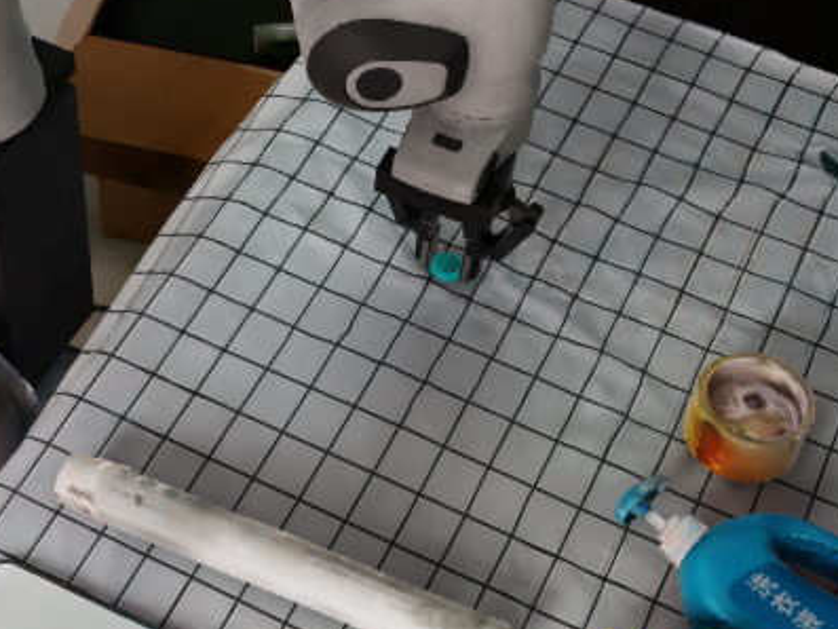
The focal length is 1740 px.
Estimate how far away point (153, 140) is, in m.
1.904
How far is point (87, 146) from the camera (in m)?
1.916
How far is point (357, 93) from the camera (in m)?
1.195
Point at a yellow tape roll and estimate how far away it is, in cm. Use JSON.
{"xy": [708, 448], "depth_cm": 130.6}
